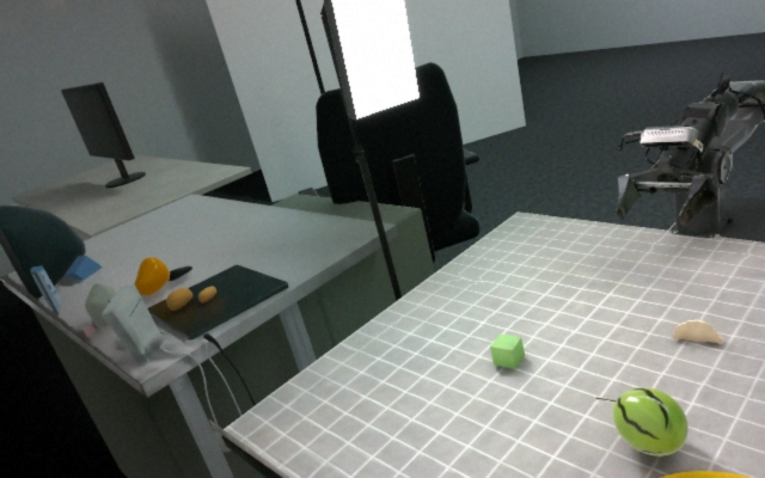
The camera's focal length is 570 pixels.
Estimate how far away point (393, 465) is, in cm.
70.7
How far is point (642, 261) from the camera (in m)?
1.004
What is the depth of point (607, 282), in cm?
96.7
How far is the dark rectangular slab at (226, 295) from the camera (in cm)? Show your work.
Physical span ~ 24.6 cm
Endpoints: (167, 325), (267, 275)
Span in the image = sqrt((267 - 167)**2 + (325 - 275)**2) = 112 px
Depth = focal length * physical span / span in the image = 570 * 24.6 / 112 = 125.2 cm
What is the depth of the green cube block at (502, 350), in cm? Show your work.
Physical span ~ 5.3 cm
Endpoints: (490, 348), (524, 354)
Span in the image = sqrt((524 - 490)**2 + (354 - 348)**2) = 35 px
Depth = focal length * physical span / span in the image = 570 * 5.3 / 35 = 86.3 cm
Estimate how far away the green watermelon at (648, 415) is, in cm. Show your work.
Physical span ~ 6.8 cm
Endpoints: (620, 434), (674, 400)
Span in the image = sqrt((674 - 620)**2 + (434 - 400)**2) = 64 px
Depth = focal length * physical span / span in the image = 570 * 6.8 / 64 = 60.6 cm
